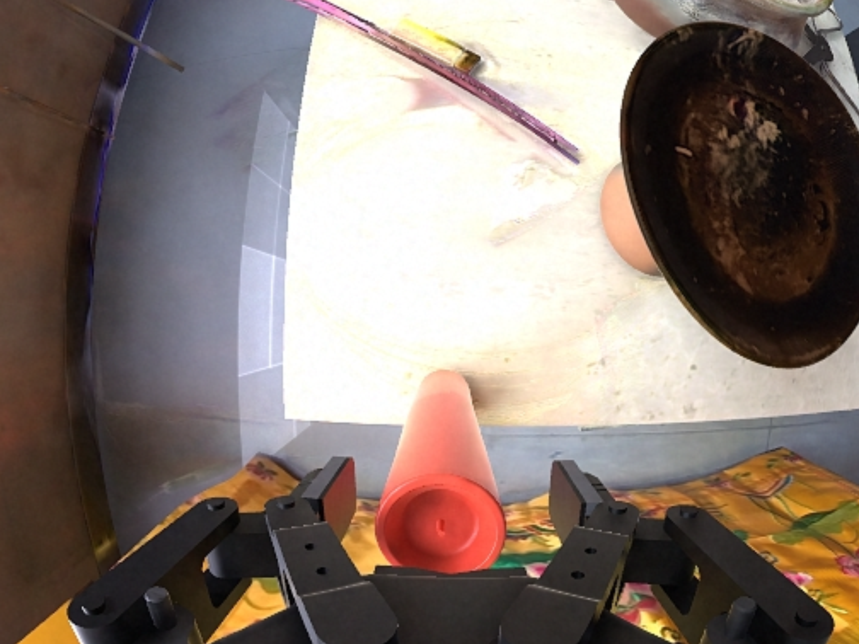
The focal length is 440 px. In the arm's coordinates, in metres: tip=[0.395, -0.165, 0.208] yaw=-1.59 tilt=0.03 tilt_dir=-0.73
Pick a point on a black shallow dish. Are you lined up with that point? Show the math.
Black shallow dish: pixel (703, 103)
Where the gripper would land: (450, 393)
Gap right in the picture ≈ 0.129 m
Gap up in the picture ≈ 0.175 m
Picture right, in the arm's axes = (cos(yaw), sin(yaw)) = (cos(-1.59), sin(-1.59)) = (-0.019, -1.000)
Picture up, in the arm's axes = (-sin(yaw), cos(yaw)) = (1.000, -0.019)
Move = gap right * picture right + gap up * picture up = 0.129 * (-0.019, -1.000) + 0.175 * (1.000, -0.019) = (0.173, -0.132) m
Goal = tip + move = (0.395, -0.165) + (0.173, -0.132) = (0.568, -0.297) m
Length of the move = sqrt(0.173^2 + (-0.132)^2) = 0.218 m
Lined up (within 0.02 m)? 0.218 >= 0.02, so no
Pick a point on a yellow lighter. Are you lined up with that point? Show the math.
Yellow lighter: pixel (454, 51)
Where the gripper would land: (450, 393)
Gap right in the picture ≈ -0.002 m
Gap up in the picture ≈ 0.263 m
Picture right, in the arm's axes = (cos(yaw), sin(yaw)) = (cos(-1.59), sin(-1.59)) = (-0.019, -1.000)
Picture up, in the arm's axes = (-sin(yaw), cos(yaw)) = (1.000, -0.019)
Move = gap right * picture right + gap up * picture up = -0.002 * (-0.019, -1.000) + 0.263 * (1.000, -0.019) = (0.263, -0.003) m
Goal = tip + move = (0.395, -0.165) + (0.263, -0.003) = (0.658, -0.168) m
Length of the move = sqrt(0.263^2 + (-0.003)^2) = 0.263 m
Lined up (within 0.02 m)? 0.263 >= 0.02, so no
